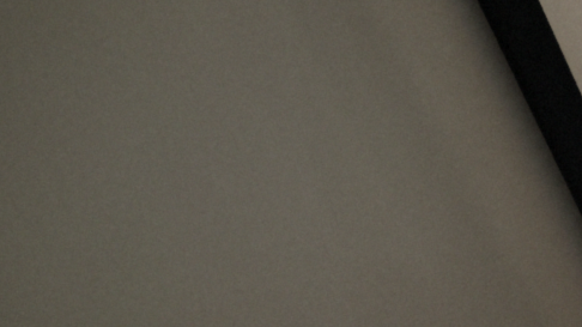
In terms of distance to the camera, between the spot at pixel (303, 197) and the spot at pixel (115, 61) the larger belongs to the spot at pixel (303, 197).
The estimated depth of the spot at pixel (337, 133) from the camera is 64.0 centimetres.
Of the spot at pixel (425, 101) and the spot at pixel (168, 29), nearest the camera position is the spot at pixel (168, 29).
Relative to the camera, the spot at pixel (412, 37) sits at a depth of 67.5 centimetres.
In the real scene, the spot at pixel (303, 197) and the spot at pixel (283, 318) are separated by 4.2 centimetres, point to point.
